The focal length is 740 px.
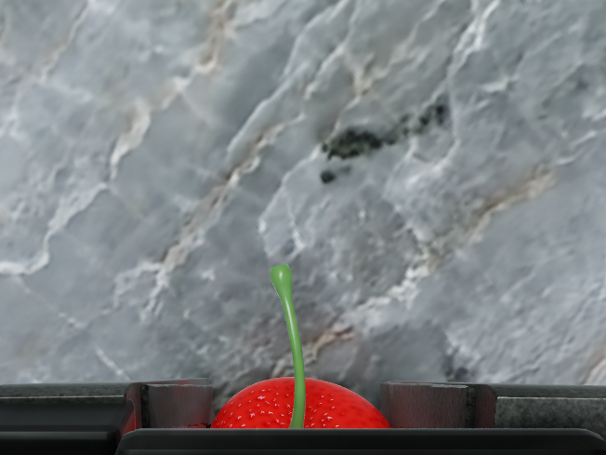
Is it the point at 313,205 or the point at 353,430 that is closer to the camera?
the point at 353,430

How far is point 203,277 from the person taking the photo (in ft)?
0.513

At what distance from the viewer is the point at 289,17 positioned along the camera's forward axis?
143 mm

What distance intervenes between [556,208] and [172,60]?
83mm

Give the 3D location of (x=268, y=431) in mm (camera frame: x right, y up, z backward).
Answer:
(-4, -22, -79)

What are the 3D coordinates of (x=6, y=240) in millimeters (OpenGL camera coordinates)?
(-62, -3, -154)

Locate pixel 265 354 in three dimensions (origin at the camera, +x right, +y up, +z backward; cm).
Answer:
(-0.8, -2.7, -16.1)

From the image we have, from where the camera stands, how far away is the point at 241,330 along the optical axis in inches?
6.27

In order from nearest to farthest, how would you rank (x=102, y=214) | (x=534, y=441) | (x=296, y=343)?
(x=534, y=441) → (x=296, y=343) → (x=102, y=214)

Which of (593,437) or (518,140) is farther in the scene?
(518,140)

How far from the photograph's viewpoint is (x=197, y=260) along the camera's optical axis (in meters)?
0.155

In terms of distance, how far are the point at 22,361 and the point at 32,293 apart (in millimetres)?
16

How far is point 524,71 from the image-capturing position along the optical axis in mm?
147

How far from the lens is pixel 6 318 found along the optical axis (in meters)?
0.158

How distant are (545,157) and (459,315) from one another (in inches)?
1.46

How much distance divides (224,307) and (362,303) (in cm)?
2.9

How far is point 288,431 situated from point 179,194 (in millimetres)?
82

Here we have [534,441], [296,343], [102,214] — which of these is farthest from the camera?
[102,214]

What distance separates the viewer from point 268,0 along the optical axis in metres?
0.143

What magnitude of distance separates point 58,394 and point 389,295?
3.37 inches

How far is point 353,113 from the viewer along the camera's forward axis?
0.148m

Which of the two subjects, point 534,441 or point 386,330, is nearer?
point 534,441

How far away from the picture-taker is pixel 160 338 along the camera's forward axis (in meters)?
0.159
